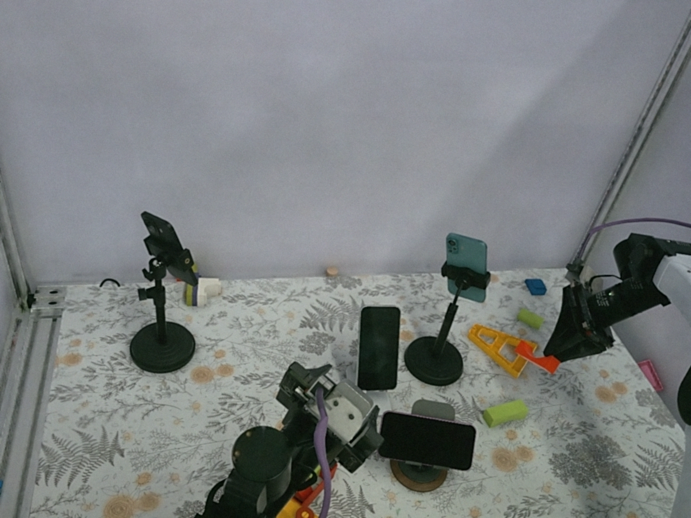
In camera coordinates, the phone stand at pixel x=433, y=479 has a depth of 1017 millimetres.
Checking pixel x=401, y=297 against the black phone holder at pixel x=163, y=340, the one with less depth is the black phone holder at pixel x=163, y=340.
The range from the camera to the red block at pixel x=543, y=362 is 1061 millimetres.
Straight-line distance, the red block at pixel x=543, y=362 to the phone stand at pixel x=433, y=479: 264 millimetres.
